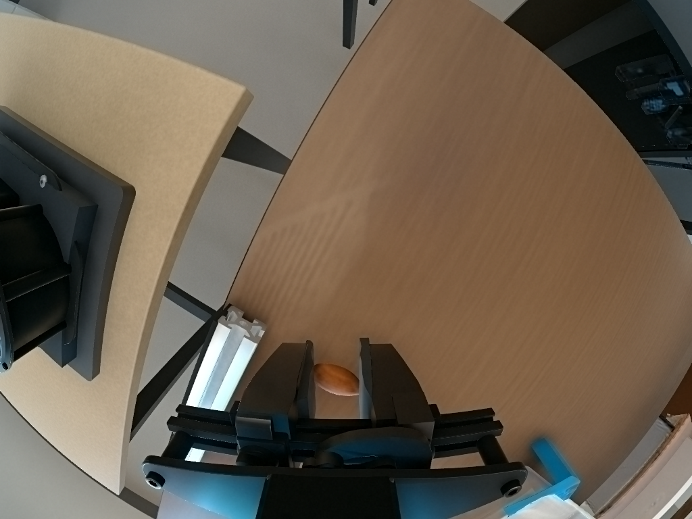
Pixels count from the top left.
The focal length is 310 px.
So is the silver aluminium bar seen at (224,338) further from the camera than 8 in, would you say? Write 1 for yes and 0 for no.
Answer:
0
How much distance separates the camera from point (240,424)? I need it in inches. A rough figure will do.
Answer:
3
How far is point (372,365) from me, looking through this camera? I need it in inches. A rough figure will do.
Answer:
4
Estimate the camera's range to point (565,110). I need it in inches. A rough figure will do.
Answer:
5
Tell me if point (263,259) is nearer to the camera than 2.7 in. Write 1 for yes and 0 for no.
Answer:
0
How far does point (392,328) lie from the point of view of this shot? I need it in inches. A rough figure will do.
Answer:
6
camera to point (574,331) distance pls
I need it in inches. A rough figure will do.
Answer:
6
